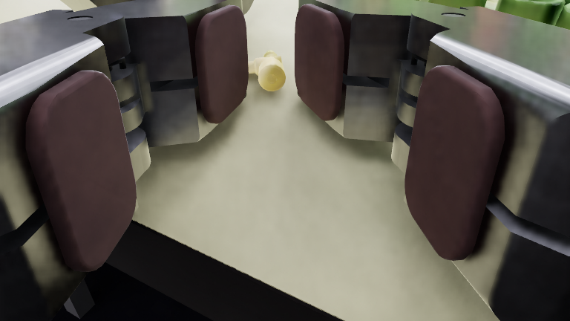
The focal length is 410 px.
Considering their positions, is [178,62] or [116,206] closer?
[116,206]

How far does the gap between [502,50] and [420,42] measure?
0.026 m

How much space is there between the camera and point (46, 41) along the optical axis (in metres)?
0.068

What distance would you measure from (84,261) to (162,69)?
54mm

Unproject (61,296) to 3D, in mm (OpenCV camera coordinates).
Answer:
(-33, 20, 62)

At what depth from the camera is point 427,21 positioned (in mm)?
83

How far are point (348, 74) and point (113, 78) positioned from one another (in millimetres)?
56

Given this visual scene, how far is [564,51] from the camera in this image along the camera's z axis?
0.203 ft

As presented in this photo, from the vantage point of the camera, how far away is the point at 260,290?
0.291 ft

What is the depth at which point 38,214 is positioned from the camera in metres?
0.059

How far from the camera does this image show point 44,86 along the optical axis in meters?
0.056

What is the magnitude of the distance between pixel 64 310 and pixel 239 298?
0.960m

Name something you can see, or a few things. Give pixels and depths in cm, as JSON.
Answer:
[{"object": "yellow connector", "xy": [269, 80], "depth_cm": 14.9}]

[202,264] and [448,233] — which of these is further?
[202,264]

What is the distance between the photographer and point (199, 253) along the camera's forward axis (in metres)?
0.093

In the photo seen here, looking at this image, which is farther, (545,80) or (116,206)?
(116,206)

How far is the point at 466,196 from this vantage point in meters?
0.060

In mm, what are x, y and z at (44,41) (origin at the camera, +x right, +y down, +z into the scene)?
(-39, -19, 68)
